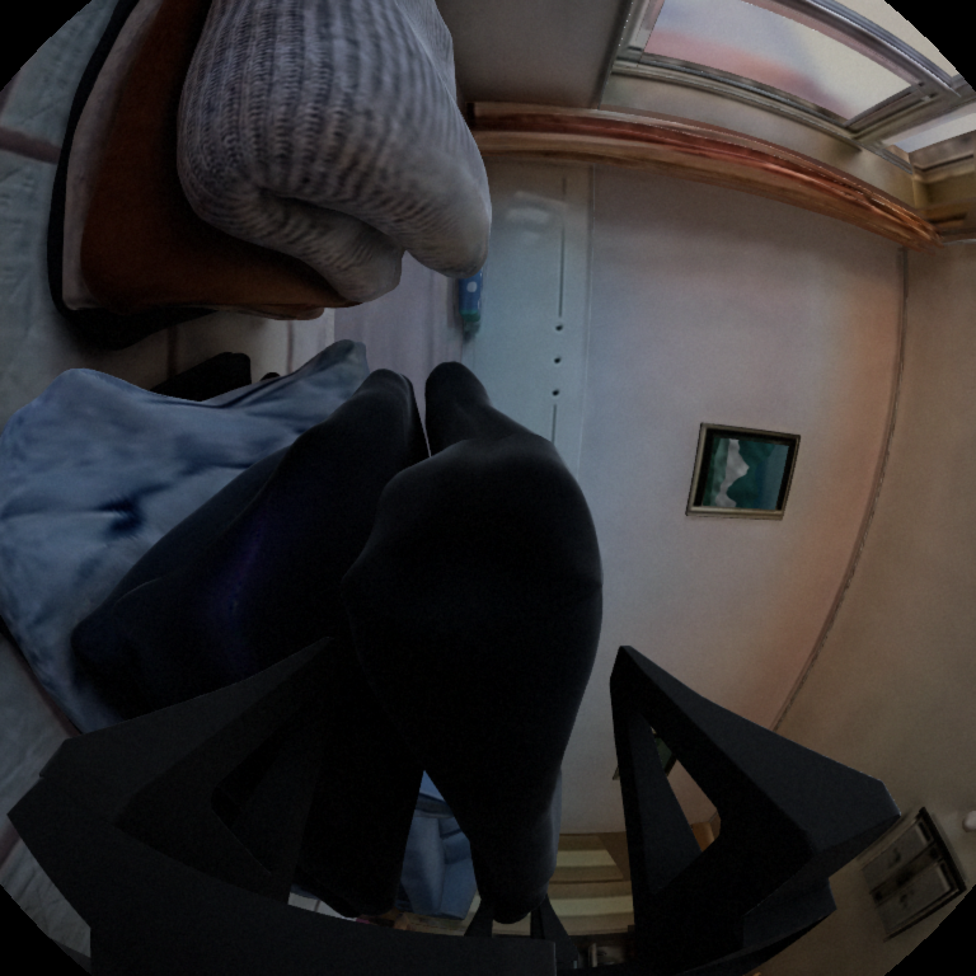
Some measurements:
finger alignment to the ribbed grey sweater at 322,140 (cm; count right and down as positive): -5.4, -15.2
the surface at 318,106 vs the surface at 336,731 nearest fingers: surface at 336,731
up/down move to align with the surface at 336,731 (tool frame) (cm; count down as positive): 5.1
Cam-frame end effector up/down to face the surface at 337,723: down
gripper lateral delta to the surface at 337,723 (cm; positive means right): -5.3
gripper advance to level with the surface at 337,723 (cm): 1.3
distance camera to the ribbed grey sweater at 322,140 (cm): 10.4
